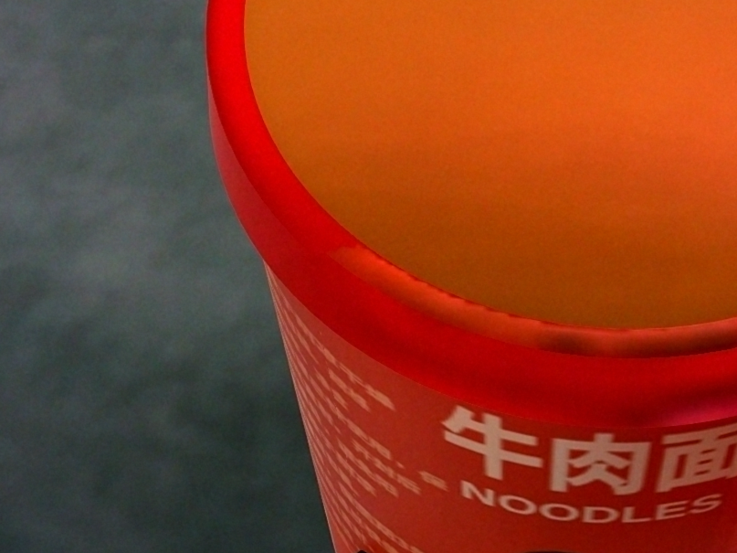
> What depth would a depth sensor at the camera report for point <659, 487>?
Somewhere near 49.2 centimetres.
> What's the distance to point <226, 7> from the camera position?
Somewhere near 48.8 centimetres.
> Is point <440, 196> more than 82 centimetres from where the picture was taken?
Nope.
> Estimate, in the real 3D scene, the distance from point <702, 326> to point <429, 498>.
That's roughly 6.7 centimetres.
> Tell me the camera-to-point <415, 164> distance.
Its depth is about 47.4 centimetres.
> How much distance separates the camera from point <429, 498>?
51.0 centimetres from the camera.
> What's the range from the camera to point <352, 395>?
50.0 centimetres or so.
